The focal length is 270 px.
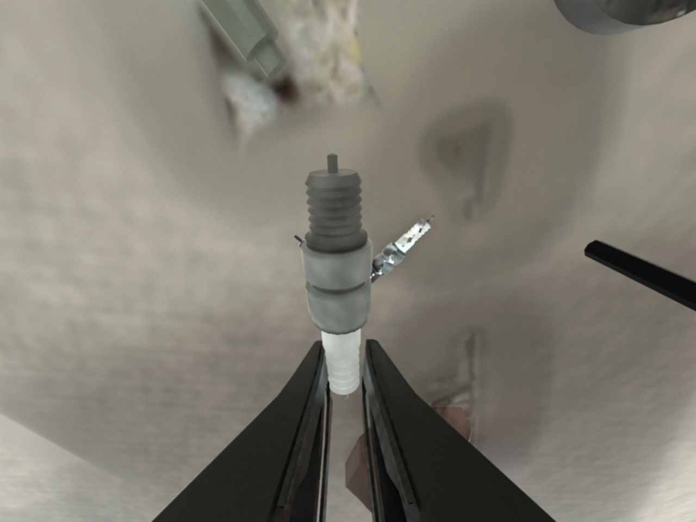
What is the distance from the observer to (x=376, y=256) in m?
0.242

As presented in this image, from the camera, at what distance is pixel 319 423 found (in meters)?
0.082

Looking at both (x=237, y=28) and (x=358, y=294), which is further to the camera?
(x=237, y=28)

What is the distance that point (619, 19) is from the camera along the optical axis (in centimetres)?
15.1

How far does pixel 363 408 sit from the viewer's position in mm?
85

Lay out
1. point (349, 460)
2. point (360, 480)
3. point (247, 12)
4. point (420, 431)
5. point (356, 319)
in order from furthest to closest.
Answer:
point (349, 460) > point (360, 480) > point (247, 12) > point (356, 319) > point (420, 431)

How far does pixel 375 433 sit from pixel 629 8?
25.2 centimetres

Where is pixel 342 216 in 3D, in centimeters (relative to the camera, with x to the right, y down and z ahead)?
(-0.1, -1.0, 5.9)

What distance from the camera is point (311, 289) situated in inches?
2.79

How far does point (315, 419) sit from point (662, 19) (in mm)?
269

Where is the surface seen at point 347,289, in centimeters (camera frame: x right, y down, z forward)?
(0.0, 0.7, 6.7)

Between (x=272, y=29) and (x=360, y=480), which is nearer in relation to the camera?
(x=272, y=29)

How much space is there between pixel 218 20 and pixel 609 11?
0.715 feet

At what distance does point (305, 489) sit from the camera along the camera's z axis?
0.235 ft

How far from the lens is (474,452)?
0.045 m

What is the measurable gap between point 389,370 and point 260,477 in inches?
1.64

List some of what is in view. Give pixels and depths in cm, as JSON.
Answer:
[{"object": "small socket", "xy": [262, 36], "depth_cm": 15.0}, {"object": "spark plug", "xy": [382, 268], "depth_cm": 23.5}]

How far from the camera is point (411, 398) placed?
0.200 ft
